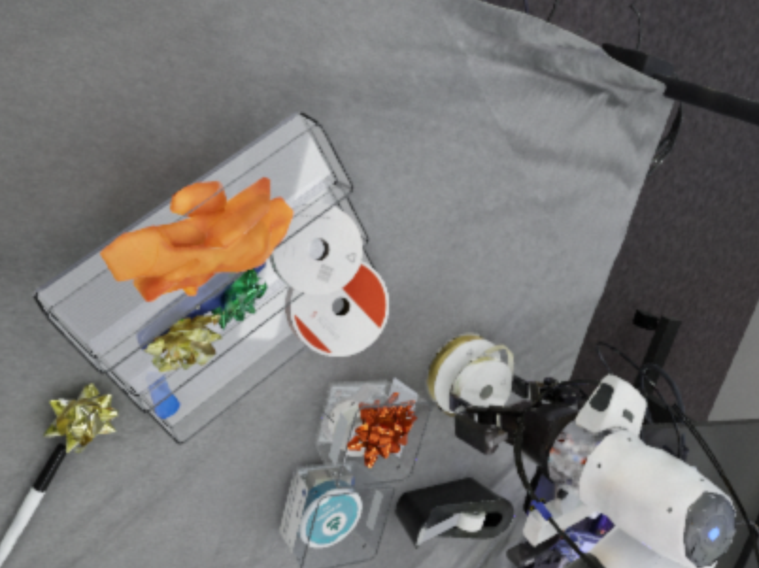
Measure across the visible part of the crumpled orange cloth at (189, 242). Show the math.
Physical span ≈ 15.1 cm
Opposite edges: (115, 280), (281, 197)
Apparent span = sqrt((281 - 115)^2 + (280 - 197)^2) = 186 px
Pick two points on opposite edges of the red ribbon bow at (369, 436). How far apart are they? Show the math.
Physical span ≈ 5.6 cm
Opposite edges: (348, 449), (394, 422)
Apparent span = sqrt((394 - 348)^2 + (449 - 422)^2) = 53 px
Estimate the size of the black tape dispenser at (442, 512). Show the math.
Physical span ≈ 15.5 cm
Opposite edges: (397, 518), (511, 504)
Apparent span = sqrt((511 - 397)^2 + (518 - 504)^2) = 115 px
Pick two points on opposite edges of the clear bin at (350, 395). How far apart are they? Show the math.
Physical span ≈ 12.1 cm
Opposite edges: (357, 486), (384, 381)
Apparent span = sqrt((384 - 357)^2 + (486 - 381)^2) = 108 px
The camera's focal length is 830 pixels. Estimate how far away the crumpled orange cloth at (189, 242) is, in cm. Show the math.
Distance = focal length * physical span / apparent span = 830 * 15.1 / 186 = 67.4 cm
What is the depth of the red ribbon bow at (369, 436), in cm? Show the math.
Distance = focal length * physical span / apparent span = 830 * 5.6 / 53 = 87.7 cm
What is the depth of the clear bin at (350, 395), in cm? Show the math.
Distance = focal length * physical span / apparent span = 830 * 12.1 / 108 = 93.0 cm
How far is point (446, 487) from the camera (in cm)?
109.4
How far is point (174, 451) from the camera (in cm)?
83.3
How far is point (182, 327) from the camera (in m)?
0.71
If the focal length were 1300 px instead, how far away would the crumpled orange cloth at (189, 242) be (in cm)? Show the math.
Distance = focal length * physical span / apparent span = 1300 * 15.1 / 186 = 105.5 cm
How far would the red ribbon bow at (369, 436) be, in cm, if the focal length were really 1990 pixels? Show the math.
Distance = focal length * physical span / apparent span = 1990 * 5.6 / 53 = 210.3 cm
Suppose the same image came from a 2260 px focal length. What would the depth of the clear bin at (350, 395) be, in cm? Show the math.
Distance = focal length * physical span / apparent span = 2260 * 12.1 / 108 = 253.2 cm
